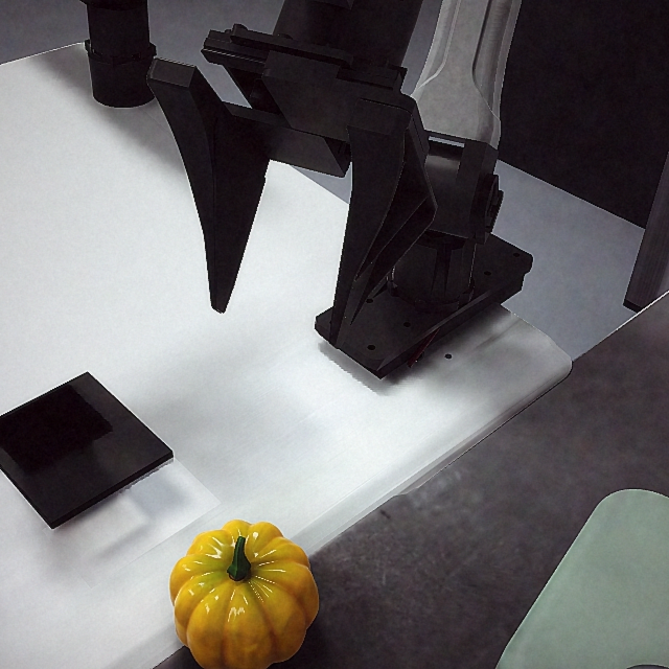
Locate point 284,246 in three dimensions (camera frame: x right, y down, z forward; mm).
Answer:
(-44, -78, 824)

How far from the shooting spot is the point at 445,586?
571mm

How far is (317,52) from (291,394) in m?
0.369

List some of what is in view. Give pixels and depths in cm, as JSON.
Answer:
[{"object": "yellow pumpkin", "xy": [241, 579], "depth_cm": 50.6}]

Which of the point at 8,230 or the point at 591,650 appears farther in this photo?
the point at 8,230

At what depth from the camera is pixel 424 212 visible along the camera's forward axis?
0.431m

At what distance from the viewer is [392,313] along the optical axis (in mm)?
727

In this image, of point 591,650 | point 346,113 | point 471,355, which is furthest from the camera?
point 471,355

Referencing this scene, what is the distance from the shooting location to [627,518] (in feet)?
1.645

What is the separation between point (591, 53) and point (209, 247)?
197.7 centimetres

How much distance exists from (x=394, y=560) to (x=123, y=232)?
0.401 meters

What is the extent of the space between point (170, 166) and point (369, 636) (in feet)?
1.742

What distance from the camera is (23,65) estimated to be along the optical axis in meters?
1.050

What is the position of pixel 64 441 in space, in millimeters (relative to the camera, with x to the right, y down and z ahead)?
(-183, 73, 634)

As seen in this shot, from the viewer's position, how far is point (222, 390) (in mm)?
686

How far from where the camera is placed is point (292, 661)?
528mm

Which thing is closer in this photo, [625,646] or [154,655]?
[625,646]

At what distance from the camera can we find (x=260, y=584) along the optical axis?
50.1 cm
